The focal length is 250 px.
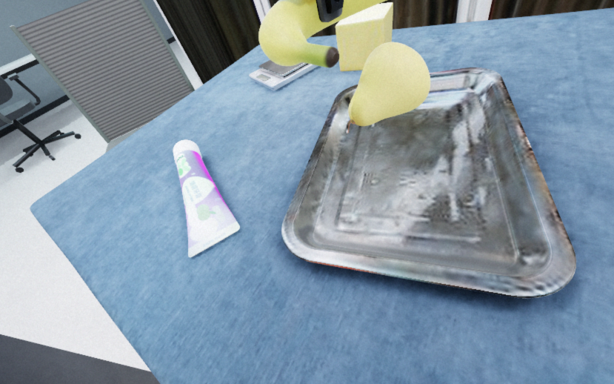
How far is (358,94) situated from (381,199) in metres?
0.126

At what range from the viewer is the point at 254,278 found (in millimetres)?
205

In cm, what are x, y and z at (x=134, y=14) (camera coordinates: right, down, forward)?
(-74.6, -76.4, 108.5)

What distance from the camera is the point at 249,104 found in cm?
43.5

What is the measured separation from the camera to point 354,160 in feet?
0.875

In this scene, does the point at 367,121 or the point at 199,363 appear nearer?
the point at 199,363

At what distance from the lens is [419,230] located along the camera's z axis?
19.5cm

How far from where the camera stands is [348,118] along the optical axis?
1.061 feet

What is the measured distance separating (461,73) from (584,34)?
17.3 cm

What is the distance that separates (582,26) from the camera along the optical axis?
1.088 ft

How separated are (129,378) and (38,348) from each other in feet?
0.477

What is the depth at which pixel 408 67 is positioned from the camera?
245 mm

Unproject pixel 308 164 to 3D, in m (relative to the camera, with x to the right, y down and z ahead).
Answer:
(0.001, -0.028, 0.258)

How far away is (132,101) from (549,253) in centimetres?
150.7

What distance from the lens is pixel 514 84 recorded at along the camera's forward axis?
0.941 ft

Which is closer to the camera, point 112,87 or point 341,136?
point 341,136

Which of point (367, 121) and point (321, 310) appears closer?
point (321, 310)

